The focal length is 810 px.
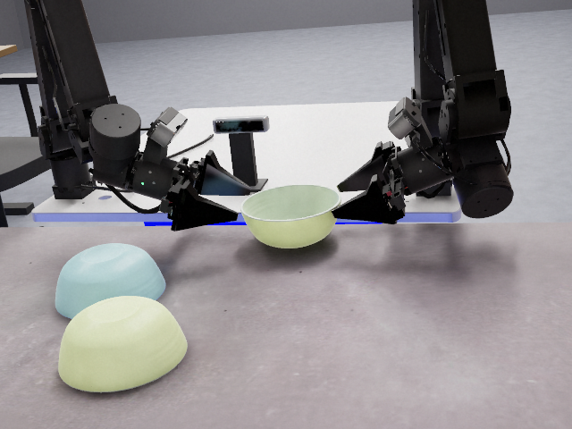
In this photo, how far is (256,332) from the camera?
0.875 m

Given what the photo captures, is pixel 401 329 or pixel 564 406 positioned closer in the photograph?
pixel 564 406

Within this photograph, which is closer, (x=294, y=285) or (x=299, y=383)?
(x=299, y=383)

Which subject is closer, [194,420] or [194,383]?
[194,420]

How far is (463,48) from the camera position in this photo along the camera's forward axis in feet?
3.080

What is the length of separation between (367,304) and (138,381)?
0.269 m

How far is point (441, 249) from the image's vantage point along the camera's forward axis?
1.023 meters

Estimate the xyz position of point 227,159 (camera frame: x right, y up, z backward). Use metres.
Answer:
(-0.108, 0.102, -1.499)

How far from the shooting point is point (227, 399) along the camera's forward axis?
763mm

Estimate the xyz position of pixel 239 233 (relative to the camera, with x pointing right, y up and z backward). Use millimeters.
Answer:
(-66, -27, -1142)

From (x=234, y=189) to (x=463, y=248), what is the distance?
1.063ft

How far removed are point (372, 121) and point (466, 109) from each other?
74.3cm

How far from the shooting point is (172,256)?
3.578 ft

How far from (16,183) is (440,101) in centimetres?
182.5

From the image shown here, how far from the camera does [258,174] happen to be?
54.82 inches

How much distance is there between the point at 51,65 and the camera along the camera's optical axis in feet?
4.012

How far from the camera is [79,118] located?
1.089 metres
